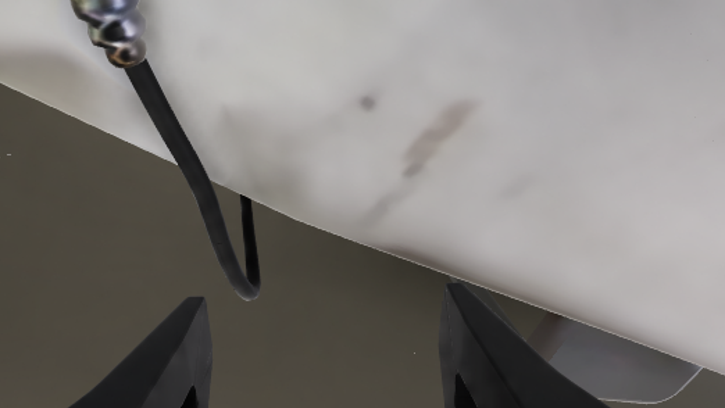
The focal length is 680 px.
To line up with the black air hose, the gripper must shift left.
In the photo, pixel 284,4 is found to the left of the gripper.
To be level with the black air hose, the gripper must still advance 166mm.
